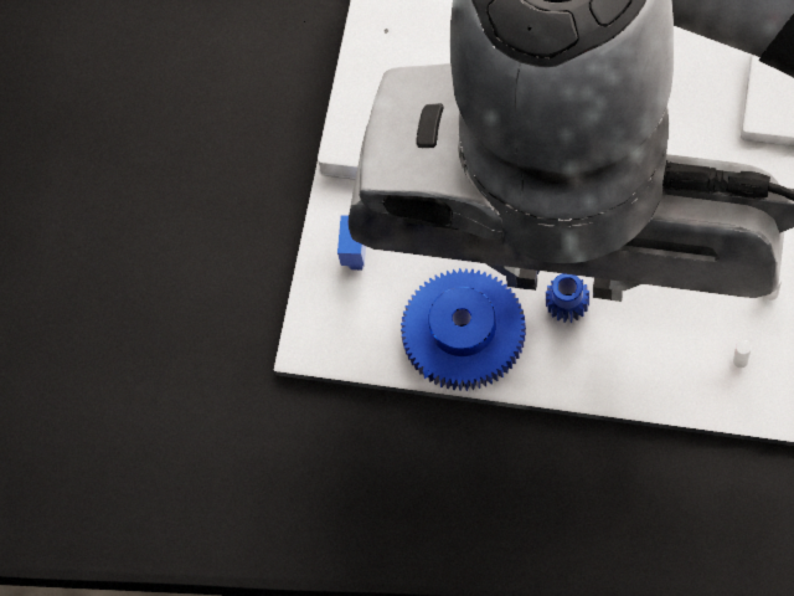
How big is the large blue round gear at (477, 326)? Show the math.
Real size ≈ 6.2 cm
Edge pixels: (402, 341), (524, 317)
Apparent size = √((524 - 402)² + (341 - 317)²) = 124 px
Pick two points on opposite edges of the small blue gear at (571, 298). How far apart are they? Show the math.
Real size ≈ 2.2 cm
Edge pixels: (545, 298), (589, 298)
Apparent size = 589 - 545 = 44 px
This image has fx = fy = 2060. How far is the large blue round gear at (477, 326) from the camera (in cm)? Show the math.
Depth = focal length × real size / apparent size = 2060 × 6.2 / 124 = 103.0 cm
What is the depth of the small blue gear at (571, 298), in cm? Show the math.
Depth = focal length × real size / apparent size = 2060 × 2.2 / 44 = 103.0 cm
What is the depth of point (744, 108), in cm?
106.6
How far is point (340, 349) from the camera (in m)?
1.04
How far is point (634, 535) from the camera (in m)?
1.00
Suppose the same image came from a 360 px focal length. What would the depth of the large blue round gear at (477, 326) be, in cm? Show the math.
Depth = focal length × real size / apparent size = 360 × 6.2 / 124 = 18.0 cm
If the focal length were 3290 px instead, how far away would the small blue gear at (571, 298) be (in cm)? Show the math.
Depth = focal length × real size / apparent size = 3290 × 2.2 / 44 = 164.5 cm
